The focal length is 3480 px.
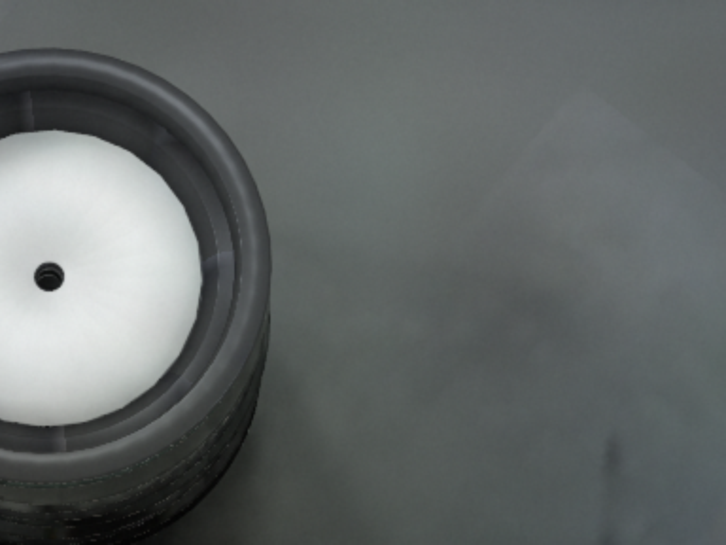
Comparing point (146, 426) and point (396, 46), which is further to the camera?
point (396, 46)

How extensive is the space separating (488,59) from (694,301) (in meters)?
0.118

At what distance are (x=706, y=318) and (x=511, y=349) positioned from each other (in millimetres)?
72

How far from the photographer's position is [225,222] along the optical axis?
1.103 m

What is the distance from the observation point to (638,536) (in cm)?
124.8

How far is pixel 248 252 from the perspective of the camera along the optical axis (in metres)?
1.090

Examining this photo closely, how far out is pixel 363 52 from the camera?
1287 mm

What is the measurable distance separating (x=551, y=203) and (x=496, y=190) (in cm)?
2.1

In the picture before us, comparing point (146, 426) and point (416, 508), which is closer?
point (146, 426)

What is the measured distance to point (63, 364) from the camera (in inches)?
43.27

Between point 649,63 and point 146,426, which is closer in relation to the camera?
point 146,426

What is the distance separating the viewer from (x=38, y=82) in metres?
1.105

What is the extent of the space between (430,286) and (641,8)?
5.25 inches

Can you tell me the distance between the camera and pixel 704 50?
1.293 metres

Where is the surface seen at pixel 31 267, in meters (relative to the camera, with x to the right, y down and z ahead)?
(-0.105, -0.002, 1.106)

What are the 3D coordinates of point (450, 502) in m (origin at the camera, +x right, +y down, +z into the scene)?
(0.031, 0.082, 1.248)

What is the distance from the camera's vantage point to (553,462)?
1.253 meters

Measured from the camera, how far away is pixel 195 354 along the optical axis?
1094mm

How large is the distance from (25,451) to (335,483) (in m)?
0.200

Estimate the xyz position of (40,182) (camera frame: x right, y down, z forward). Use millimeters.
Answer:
(-103, -29, 1113)

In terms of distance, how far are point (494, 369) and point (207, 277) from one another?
0.184m
